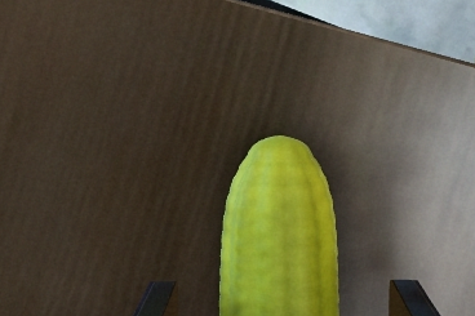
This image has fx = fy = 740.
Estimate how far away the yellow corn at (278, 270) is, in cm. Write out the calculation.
Real size ≈ 3.2 cm
Opposite edges: (219, 270), (338, 270)
Size in the image = 338 - 219 = 119 px
Distance = focal length × real size / size in the image = 740 × 3.2 / 119 = 19.9 cm
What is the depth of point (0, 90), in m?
0.219
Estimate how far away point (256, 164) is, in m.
0.195
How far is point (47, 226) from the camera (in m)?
0.219
